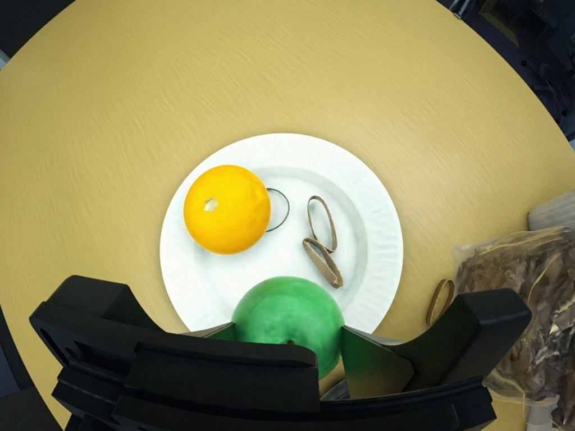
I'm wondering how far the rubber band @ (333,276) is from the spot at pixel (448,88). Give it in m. 0.302 metres.
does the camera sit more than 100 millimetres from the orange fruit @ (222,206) Yes.
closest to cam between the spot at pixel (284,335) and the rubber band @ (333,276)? The spot at pixel (284,335).
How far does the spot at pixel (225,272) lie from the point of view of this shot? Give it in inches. 9.7 inches.
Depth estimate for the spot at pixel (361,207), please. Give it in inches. 9.7 inches.
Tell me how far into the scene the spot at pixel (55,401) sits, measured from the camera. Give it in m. 0.205 metres.
